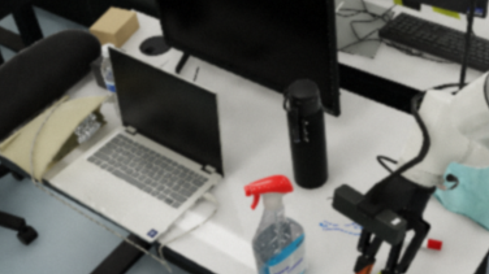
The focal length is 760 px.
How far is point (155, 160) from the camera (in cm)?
170.5
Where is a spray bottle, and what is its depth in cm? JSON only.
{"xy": [285, 249], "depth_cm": 136.8}
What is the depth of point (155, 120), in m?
1.711
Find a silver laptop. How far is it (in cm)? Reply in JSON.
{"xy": [173, 116], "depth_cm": 166.0}
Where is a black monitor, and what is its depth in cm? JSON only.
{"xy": [220, 26], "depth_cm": 180.0}
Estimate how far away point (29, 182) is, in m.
2.801
